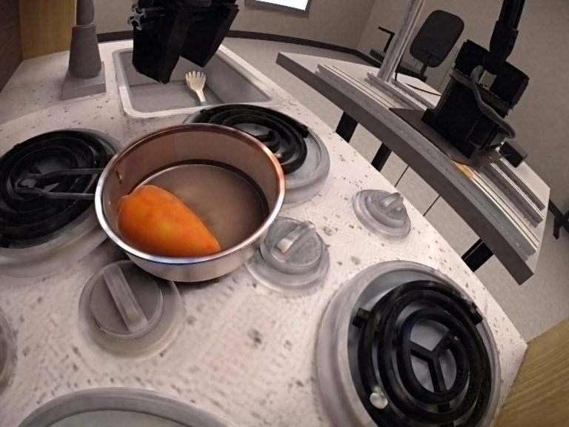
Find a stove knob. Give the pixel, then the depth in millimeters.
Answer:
(125,309), 97 millimeters

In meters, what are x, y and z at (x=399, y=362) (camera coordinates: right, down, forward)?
(0.057, 0.074, 0.116)

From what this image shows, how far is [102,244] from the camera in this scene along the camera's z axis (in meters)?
0.133

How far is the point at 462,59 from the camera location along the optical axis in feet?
0.902

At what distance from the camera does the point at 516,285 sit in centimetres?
115.7

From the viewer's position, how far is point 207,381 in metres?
0.104

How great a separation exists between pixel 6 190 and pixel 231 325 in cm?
16.4

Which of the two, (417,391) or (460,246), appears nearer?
(417,391)

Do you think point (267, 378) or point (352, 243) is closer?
point (267, 378)

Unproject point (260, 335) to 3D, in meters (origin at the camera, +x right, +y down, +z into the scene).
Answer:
(-0.012, 0.059, 0.127)

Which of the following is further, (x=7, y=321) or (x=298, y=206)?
(x=298, y=206)

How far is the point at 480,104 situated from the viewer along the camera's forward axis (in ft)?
0.802

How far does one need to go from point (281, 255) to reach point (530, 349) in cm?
22.3

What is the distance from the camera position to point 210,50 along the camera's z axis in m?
0.160

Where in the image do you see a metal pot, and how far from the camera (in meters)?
(193, 170), 0.174 meters

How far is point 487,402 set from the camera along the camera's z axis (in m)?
0.101

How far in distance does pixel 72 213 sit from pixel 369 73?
1.697 ft

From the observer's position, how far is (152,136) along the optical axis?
149mm

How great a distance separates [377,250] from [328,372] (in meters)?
0.100

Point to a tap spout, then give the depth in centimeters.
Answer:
(84, 14), 18.9 centimeters
